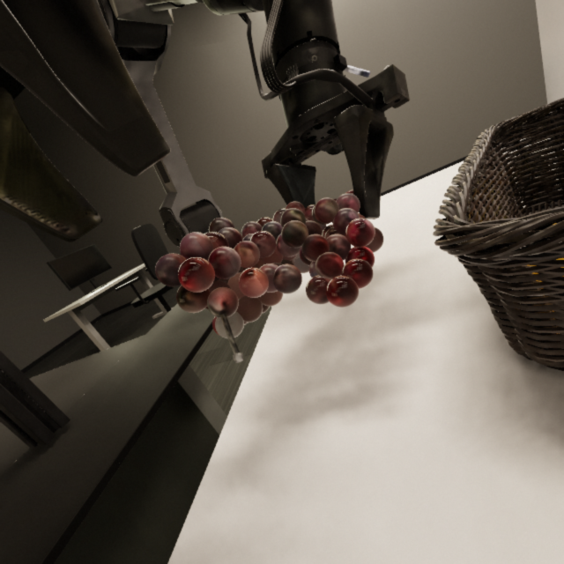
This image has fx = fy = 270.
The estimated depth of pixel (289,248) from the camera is 19 cm.
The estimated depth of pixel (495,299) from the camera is 14 cm.
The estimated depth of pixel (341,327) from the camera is 27 cm.
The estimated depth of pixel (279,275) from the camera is 17 cm.
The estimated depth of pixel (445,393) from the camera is 16 cm.
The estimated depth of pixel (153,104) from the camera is 42 cm.
